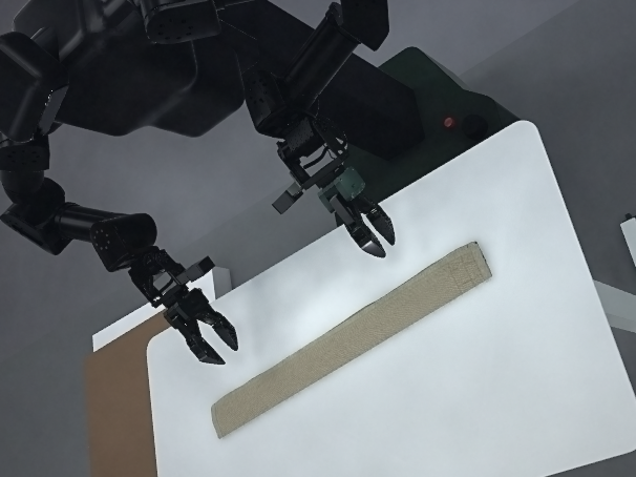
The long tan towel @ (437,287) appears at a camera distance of 4.2 feet.
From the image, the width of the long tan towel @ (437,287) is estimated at 0.3 feet.
